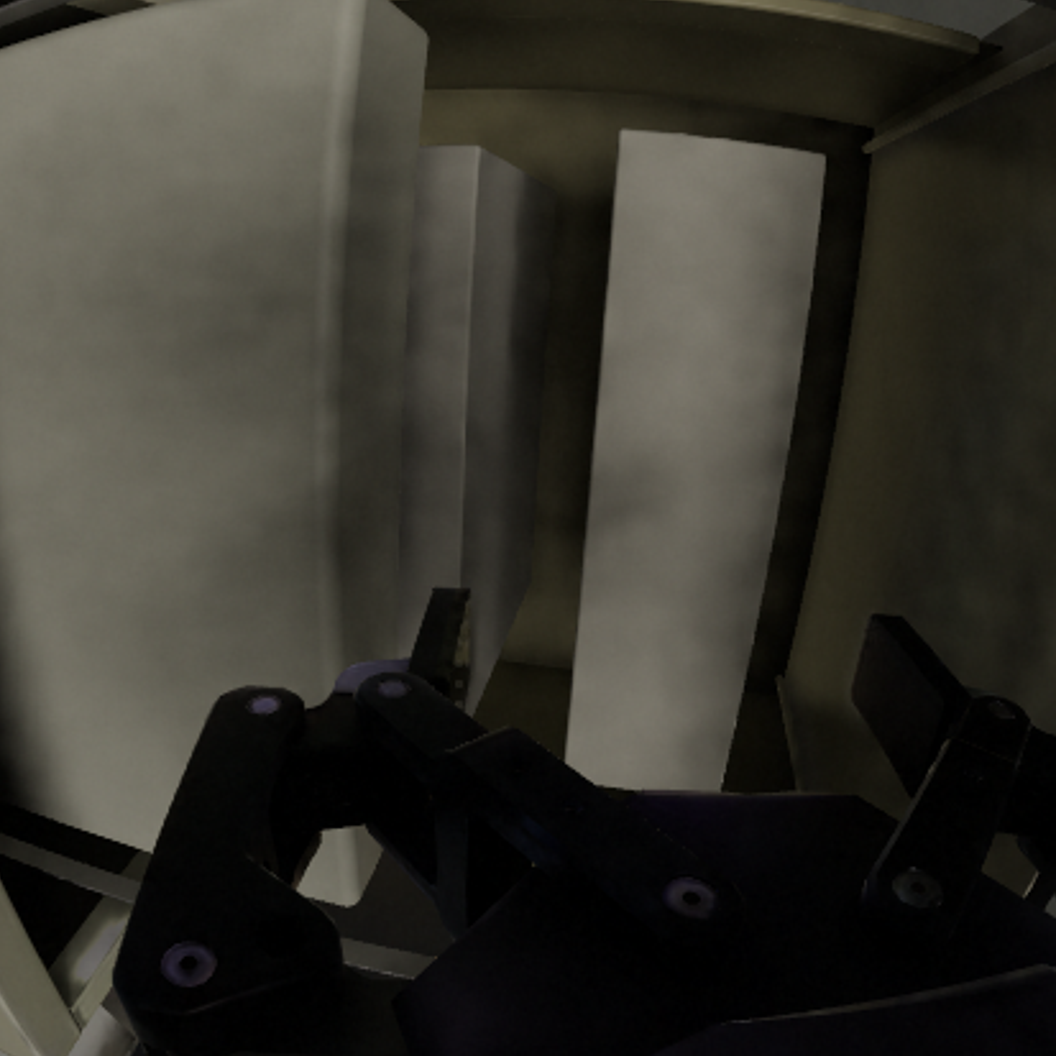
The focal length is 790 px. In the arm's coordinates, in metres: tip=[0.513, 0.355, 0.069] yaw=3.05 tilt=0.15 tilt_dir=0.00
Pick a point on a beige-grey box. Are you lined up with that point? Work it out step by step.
Beige-grey box: pixel (239, 251)
Going straight down, the gripper lands at: (667, 503)
Gap right in the picture ~ -0.115 m
Gap up in the picture ~ 0.077 m
Picture right, in the arm's axes = (cos(yaw), sin(yaw)) = (cos(3.05), sin(3.05)) = (-0.996, 0.091)
Picture up, in the arm's axes = (-sin(yaw), cos(yaw)) = (-0.091, -0.996)
Move = gap right * picture right + gap up * picture up = -0.115 * (-0.996, 0.091) + 0.077 * (-0.091, -0.996) = (0.108, -0.087) m
Goal = tip + move = (0.513, 0.355) + (0.108, -0.087) = (0.621, 0.268) m
Distance to move = sqrt(0.108**2 + (-0.087)**2) = 0.139 m
Lined up (within 0.02 m)? 0.139 >= 0.02, so no
